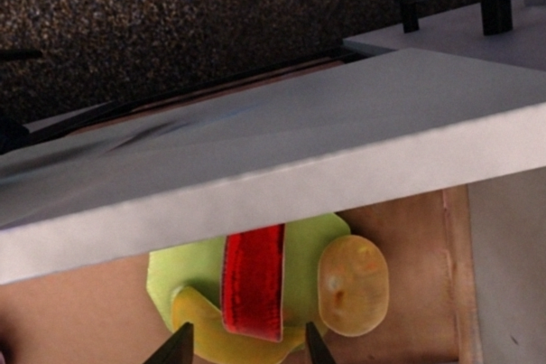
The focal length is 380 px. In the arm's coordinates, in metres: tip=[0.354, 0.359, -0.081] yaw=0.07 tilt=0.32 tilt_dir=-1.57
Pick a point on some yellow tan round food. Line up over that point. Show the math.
Yellow tan round food: at (363, 270)
Going straight down, the gripper lands at: (252, 317)
Offset right in the image ≈ 0.041 m
Offset up in the image ≈ 0.012 m
Image right, in the arm's axes = (cos(yaw), sin(yaw)) = (cos(0.07), sin(0.07)) = (0.998, 0.070)
Image up, in the arm's axes = (-sin(yaw), cos(yaw)) = (-0.070, 0.998)
Move = offset right × image right + offset up × image up = 0.041 × (0.998, 0.070) + 0.012 × (-0.070, 0.998) = (0.040, 0.015) m
New position = tip + move = (0.354, 0.359) + (0.040, 0.015) = (0.394, 0.374) m
Distance to move = √(0.040² + 0.015²) = 0.043 m
Lined up already (within 0.02 m)? 0.043 ≥ 0.02, so no
